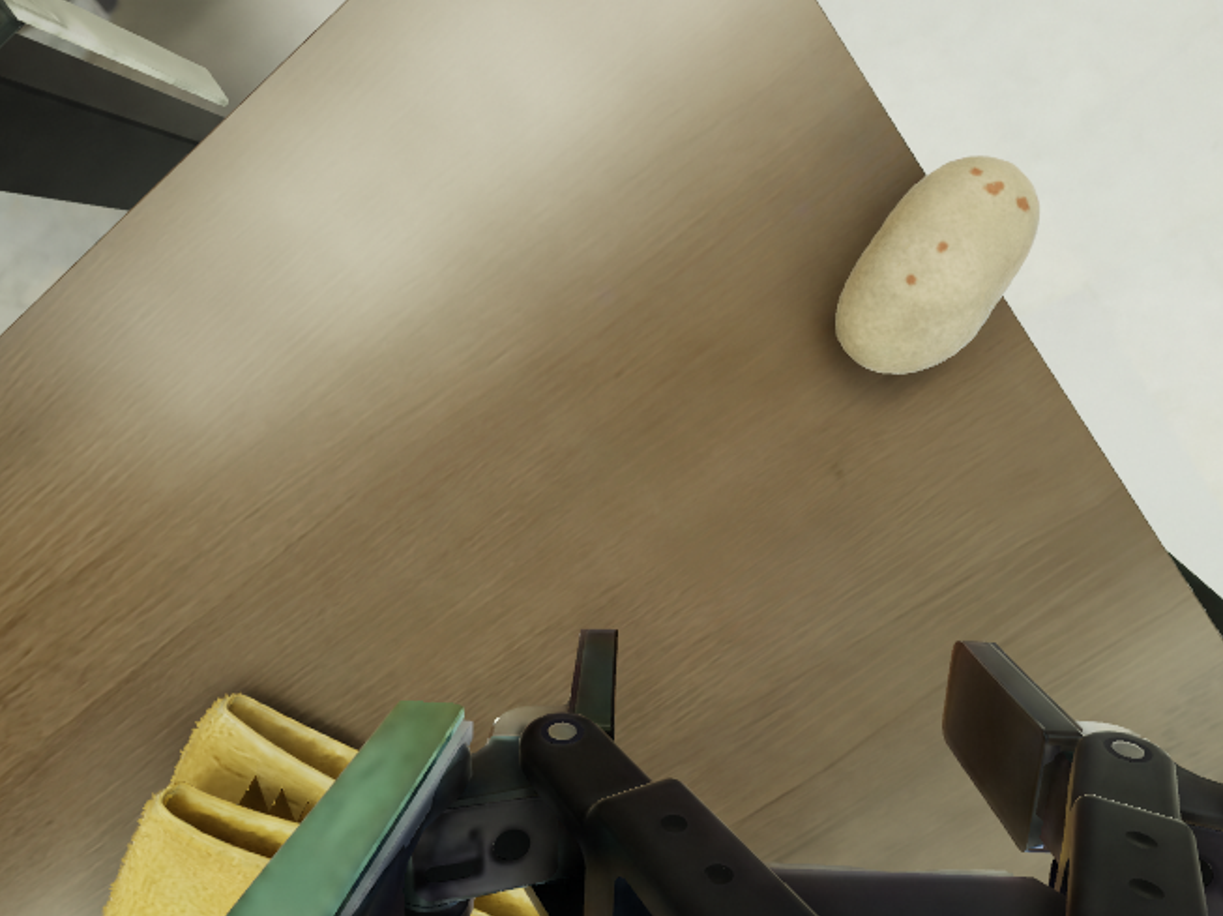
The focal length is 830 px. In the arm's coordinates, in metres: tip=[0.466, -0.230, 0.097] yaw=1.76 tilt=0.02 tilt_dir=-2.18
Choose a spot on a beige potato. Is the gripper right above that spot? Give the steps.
Beige potato: at (950, 257)
Spot straight below the gripper: (725, 526)
Offset right in the picture ≈ 0.049 m
Offset up in the picture ≈ 0.084 m
Picture right, in the arm's axes = (cos(yaw), sin(yaw)) = (cos(1.76), sin(1.76)) = (-0.188, 0.982)
Picture up, in the arm's axes = (-sin(yaw), cos(yaw)) = (-0.982, -0.188)
Move = offset right × picture right + offset up × picture up = 0.049 × (-0.188, 0.982) + 0.084 × (-0.982, -0.188) = (-0.092, 0.032) m
New position = tip + move = (0.466, -0.230) + (-0.092, 0.032) = (0.374, -0.198) m
Length of the move = √((-0.092)² + 0.032²) = 0.097 m
Lined up (within 0.02 m)? 0.097 ≥ 0.02, so no
